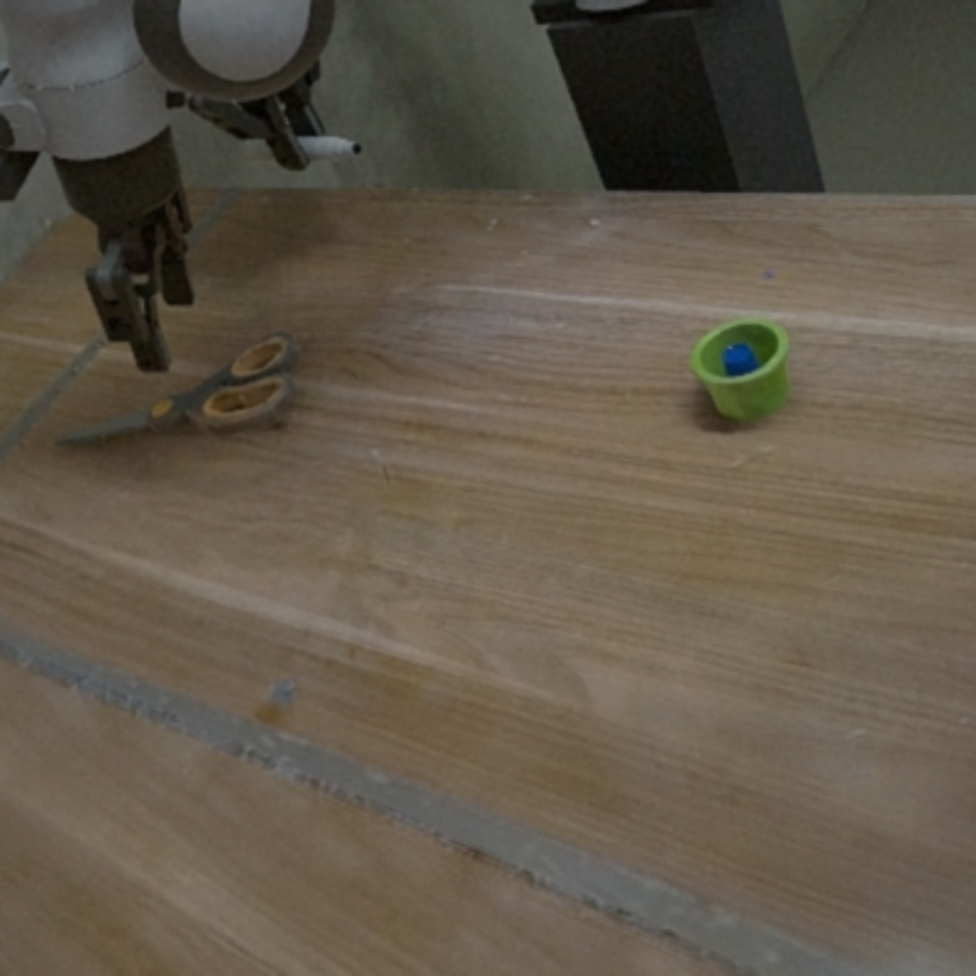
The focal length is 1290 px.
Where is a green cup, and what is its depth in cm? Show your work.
Position in the image: (769, 389)
Opposite edges: (729, 322), (761, 417)
Size in the image = √((761 - 729)² + (417 - 322)²) = 100 px
Physical size ≈ 5.6 cm
Distance from the camera = focal length × physical size / size in the image = 1290 × 5.6 / 100 = 72.2 cm
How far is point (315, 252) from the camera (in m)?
1.04
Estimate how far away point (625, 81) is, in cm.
112.7
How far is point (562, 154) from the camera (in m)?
1.89
